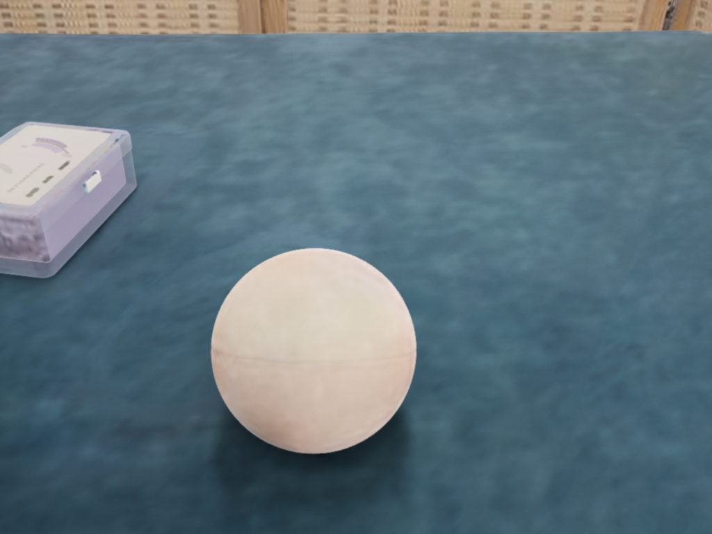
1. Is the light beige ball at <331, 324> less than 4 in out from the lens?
No
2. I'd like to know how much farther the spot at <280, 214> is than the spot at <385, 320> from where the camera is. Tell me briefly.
by 5.8 in
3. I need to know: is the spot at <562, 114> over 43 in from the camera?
No
